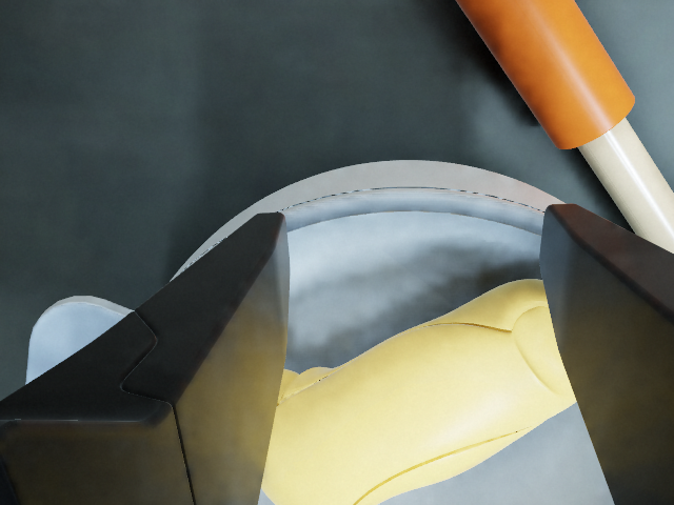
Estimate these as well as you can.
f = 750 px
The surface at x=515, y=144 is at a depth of 17.5 cm.
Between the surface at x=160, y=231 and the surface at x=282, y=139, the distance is 4.1 cm.
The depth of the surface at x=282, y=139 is 17.9 cm.
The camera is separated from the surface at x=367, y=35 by 16.7 cm.
